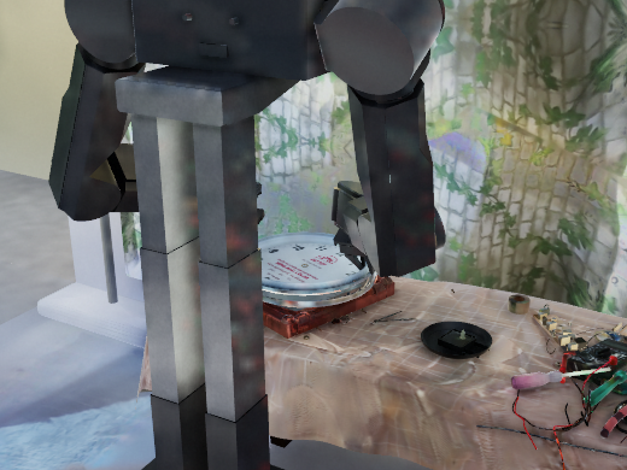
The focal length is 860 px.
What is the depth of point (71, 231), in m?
2.763
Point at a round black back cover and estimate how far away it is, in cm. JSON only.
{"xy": [439, 348], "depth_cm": 155.0}
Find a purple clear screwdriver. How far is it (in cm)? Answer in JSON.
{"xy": [555, 377], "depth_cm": 141.7}
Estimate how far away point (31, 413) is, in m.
2.203
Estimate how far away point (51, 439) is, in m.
2.101
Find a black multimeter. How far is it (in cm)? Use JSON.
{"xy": [625, 352], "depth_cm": 147.8}
